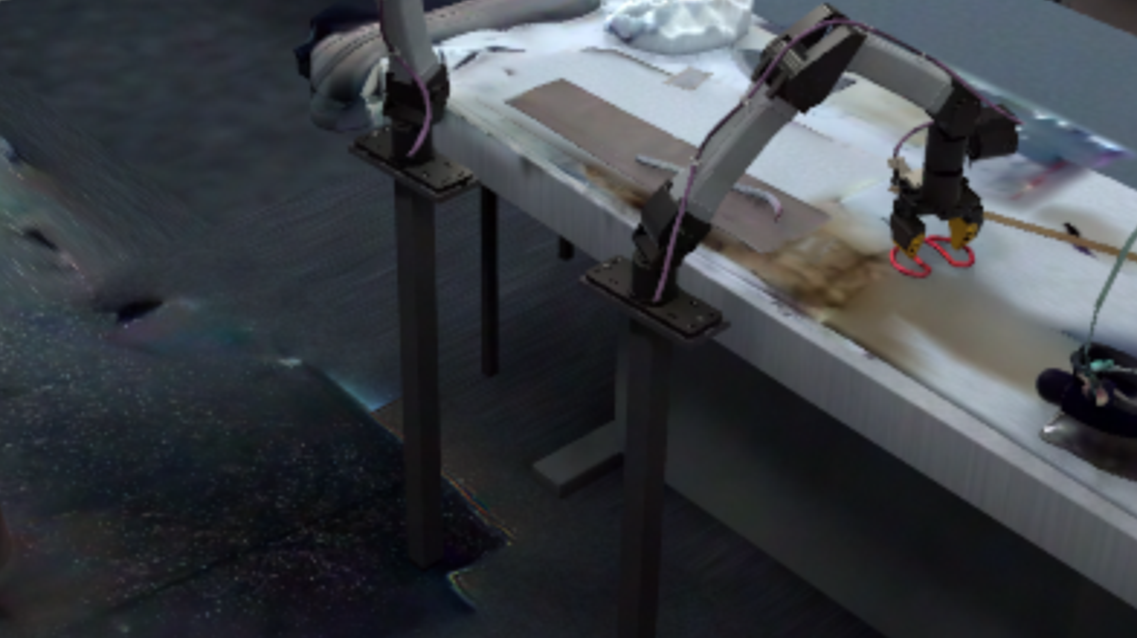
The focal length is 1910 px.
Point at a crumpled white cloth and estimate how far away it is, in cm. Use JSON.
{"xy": [688, 7], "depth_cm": 327.0}
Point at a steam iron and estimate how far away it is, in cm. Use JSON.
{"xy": [1106, 436], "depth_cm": 234.3}
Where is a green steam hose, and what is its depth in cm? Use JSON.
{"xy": [1097, 390], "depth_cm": 230.2}
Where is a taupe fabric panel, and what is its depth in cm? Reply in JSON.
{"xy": [567, 108], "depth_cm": 306.0}
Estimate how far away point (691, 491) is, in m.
3.40
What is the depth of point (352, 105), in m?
3.19
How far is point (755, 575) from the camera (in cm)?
329.5
